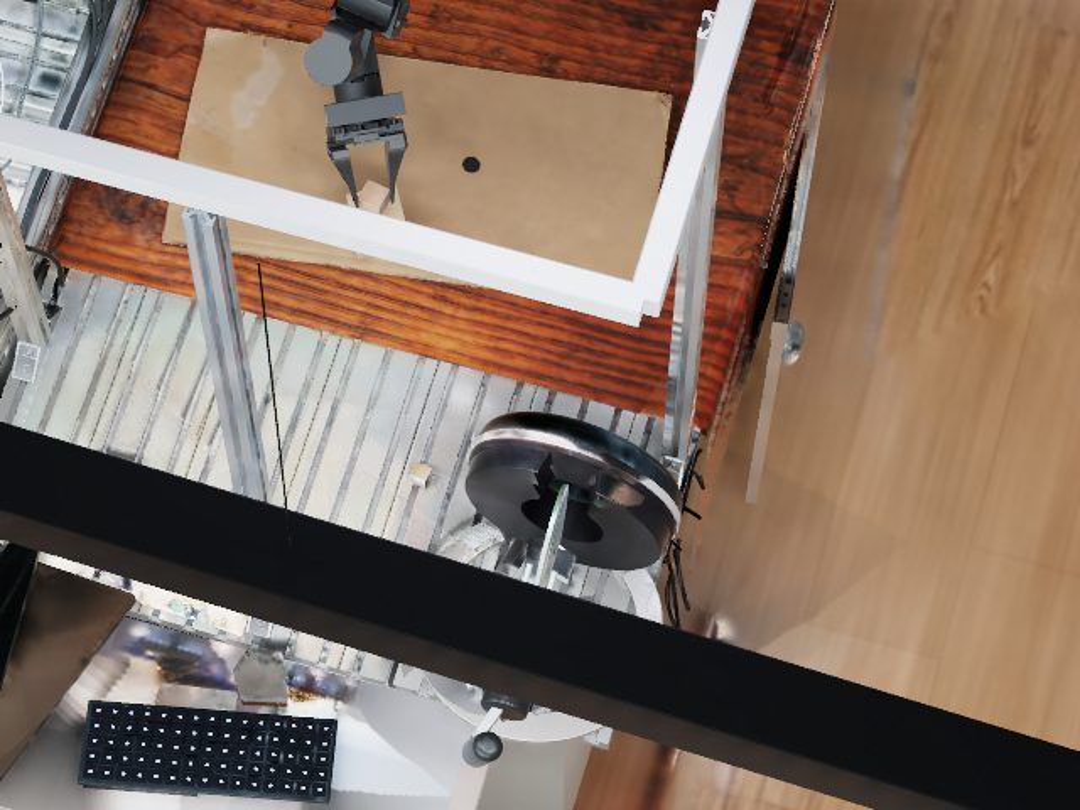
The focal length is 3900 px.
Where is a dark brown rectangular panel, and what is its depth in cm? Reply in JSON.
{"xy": [53, 642], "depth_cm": 444.4}
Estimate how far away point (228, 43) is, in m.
4.764
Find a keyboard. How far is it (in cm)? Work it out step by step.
Pixel: (248, 755)
Opposite edges: (82, 743), (333, 763)
Span in pixels = √((333 − 82)² + (763 − 743)²) = 252 px
Real span ≈ 28.4 cm
Depth = focal length × real span / span in pixels = 3900 × 28.4 / 252 = 439.5 cm
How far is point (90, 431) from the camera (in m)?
4.566
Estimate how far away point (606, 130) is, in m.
4.725
